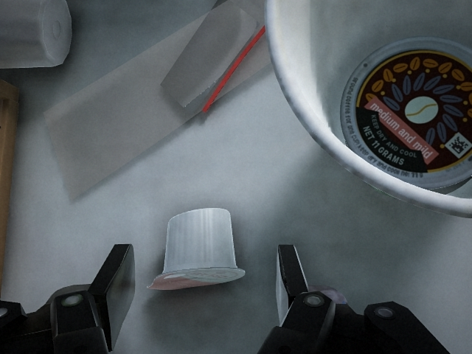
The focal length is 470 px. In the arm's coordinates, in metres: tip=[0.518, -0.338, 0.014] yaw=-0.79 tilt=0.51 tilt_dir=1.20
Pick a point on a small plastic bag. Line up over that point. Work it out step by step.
Small plastic bag: pixel (161, 80)
Spot straight below the gripper: (220, 262)
Offset right in the picture ≈ -0.029 m
Offset up in the picture ≈ 0.086 m
Picture right, in the arm's axes = (cos(yaw), sin(yaw)) = (cos(-0.79), sin(-0.79)) = (0.704, -0.710)
Picture up, in the arm's axes = (-sin(yaw), cos(yaw)) = (0.710, 0.704)
Move = offset right · picture right + offset up · picture up = -0.029 · (0.704, -0.710) + 0.086 · (0.710, 0.704) = (0.041, 0.081) m
Goal = tip + move = (0.518, -0.338) + (0.041, 0.081) = (0.559, -0.257) m
Distance to move = √(0.041² + 0.081²) = 0.091 m
Lined up already (within 0.02 m)? 0.091 ≥ 0.02, so no
